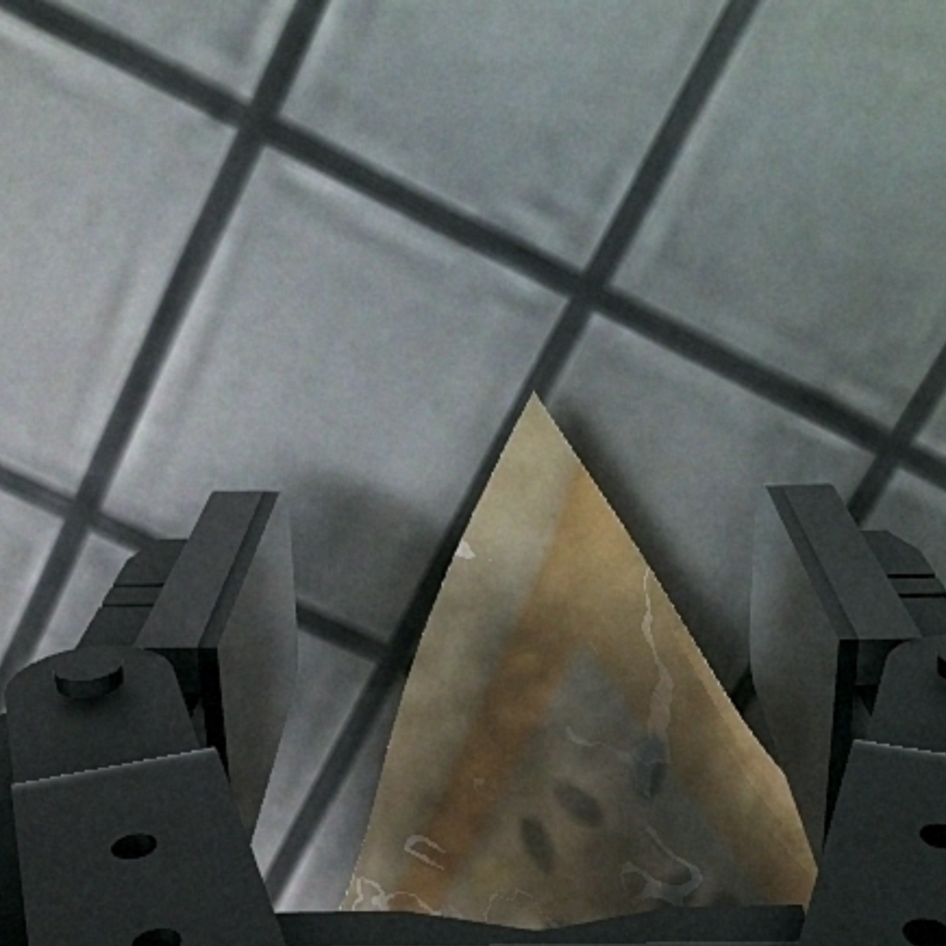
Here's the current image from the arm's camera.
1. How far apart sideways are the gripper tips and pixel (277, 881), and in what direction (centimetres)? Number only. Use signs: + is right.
-3.0
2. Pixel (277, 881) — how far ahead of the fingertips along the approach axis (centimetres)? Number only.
1.8
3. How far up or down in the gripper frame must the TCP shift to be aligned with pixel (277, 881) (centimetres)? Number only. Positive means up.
-4.7
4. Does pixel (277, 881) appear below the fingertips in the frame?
yes
